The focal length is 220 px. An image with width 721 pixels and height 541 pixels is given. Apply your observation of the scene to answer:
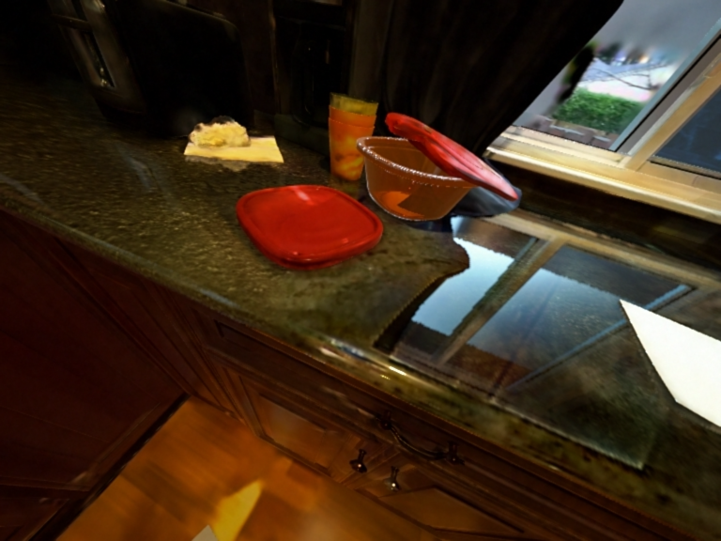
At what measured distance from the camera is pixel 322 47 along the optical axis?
1.295ft

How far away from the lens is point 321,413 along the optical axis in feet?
1.068

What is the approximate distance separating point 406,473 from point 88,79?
87.3 cm

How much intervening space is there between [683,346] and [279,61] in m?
0.763

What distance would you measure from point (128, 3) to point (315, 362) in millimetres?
540

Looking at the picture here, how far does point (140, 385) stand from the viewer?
2.016ft

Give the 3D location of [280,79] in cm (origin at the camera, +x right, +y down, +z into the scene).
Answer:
(-17.4, -41.5, 47.0)

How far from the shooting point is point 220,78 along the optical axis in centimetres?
43.4

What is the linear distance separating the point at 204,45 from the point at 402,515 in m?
1.214

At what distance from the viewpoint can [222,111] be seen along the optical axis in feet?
1.509

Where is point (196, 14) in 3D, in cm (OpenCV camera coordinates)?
(-28.0, -43.8, 37.0)

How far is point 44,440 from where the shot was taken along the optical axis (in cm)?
45.7

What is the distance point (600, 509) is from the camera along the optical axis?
20.9 centimetres

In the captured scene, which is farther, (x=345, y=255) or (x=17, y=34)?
(x=17, y=34)

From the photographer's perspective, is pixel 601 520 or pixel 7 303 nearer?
pixel 601 520

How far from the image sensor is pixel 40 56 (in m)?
0.558

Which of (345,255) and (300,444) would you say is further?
(300,444)

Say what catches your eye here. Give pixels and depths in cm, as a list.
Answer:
- white paper sheet [674,349]: 22.5 cm
- stacked cup [357,103]: 32.0 cm
- red lid [326,222]: 26.9 cm
